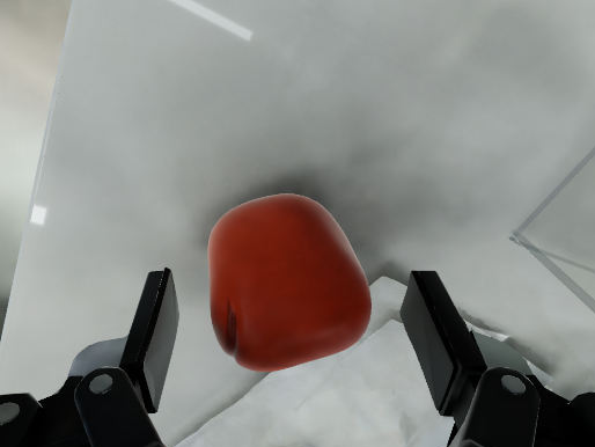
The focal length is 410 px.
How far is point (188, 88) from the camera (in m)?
0.12
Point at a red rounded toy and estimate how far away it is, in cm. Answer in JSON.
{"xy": [314, 293], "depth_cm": 10.3}
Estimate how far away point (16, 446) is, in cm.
8.1
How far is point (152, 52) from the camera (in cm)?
11.0
